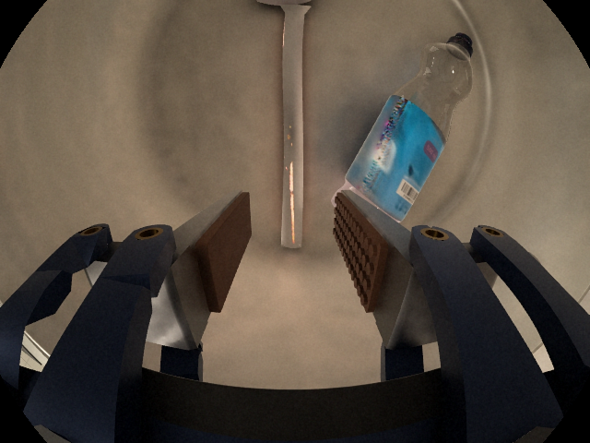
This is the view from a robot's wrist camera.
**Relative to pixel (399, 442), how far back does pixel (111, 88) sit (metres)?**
About 0.107 meters.

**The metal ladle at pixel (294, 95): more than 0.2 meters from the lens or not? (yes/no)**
No.

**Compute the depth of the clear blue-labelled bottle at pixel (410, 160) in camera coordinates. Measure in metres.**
About 0.151 meters.

